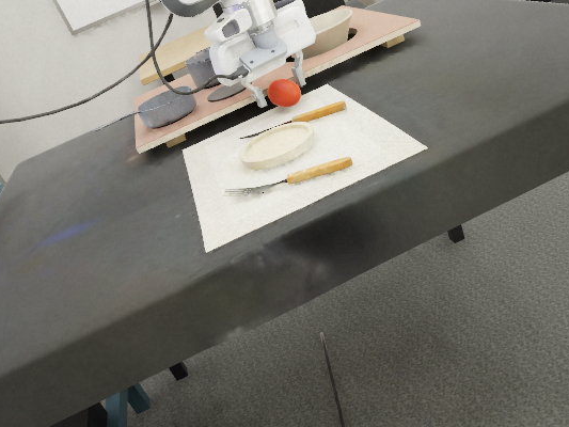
The straight-line distance between the point at 269,358 and the fork located at 322,170 is 1.121 meters.
The real-world distance between the beige round plate located at 264,156 and the gray pan located at 155,111 is approximately 0.334 meters.
The camera depth at the beige round plate located at 264,156 is 0.876 meters.
From the viewpoint of this photo, the gray pan located at 155,111 is 1.102 meters away.
The point at 425,129 and the red tomato located at 278,89 are 0.356 meters apart.
From the camera's viewpoint, the farther of the red tomato located at 278,89 and the point at 494,266 is the point at 494,266.
The distance from the camera to the point at 524,300 exceeds that to the point at 425,129 by 0.781 meters.
In camera coordinates, the point at 380,411 has a depth of 1.422 meters.
